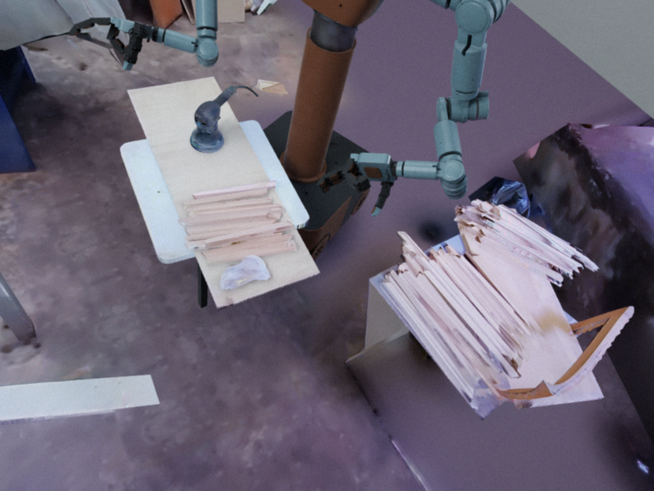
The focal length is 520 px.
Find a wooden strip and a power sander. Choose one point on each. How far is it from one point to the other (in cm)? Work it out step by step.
Wooden strip: pixel (444, 286), depth ≈ 154.3 cm
Power sander: pixel (204, 120), depth ≈ 168.9 cm
Difference in the image plane ≈ 92.3 cm
Depth difference = 168.9 − 154.3 = 14.6 cm
Straight-line distance = √(difference in the image plane² + depth difference²) = √(92.3² + 14.6²) = 93.4 cm
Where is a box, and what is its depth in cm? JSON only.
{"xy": [382, 312], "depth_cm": 171.0}
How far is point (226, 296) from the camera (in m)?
1.50
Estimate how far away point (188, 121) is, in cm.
186.5
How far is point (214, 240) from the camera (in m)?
1.56
